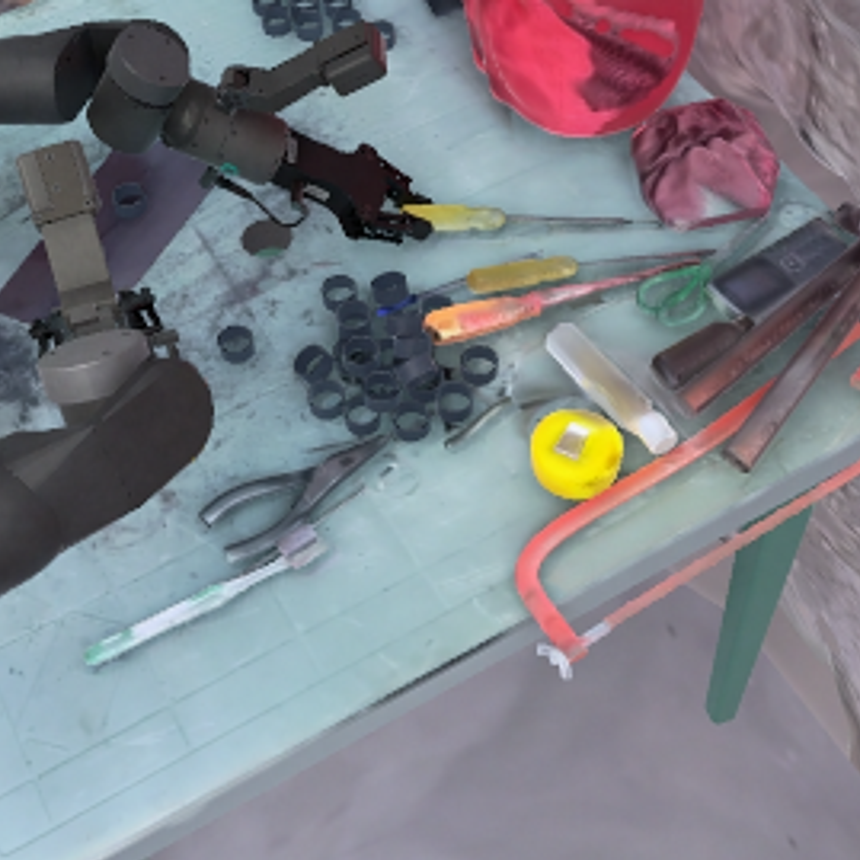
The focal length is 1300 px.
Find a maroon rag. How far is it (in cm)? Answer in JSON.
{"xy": [736, 164], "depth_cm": 108.3}
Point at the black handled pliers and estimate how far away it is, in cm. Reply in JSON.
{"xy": [298, 513], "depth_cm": 96.3}
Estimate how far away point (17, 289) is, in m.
1.12
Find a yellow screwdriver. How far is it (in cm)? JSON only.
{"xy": [474, 218], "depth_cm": 109.6}
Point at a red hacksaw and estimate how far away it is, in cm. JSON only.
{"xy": [532, 593], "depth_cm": 91.2}
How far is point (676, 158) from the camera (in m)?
1.10
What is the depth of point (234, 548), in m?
0.95
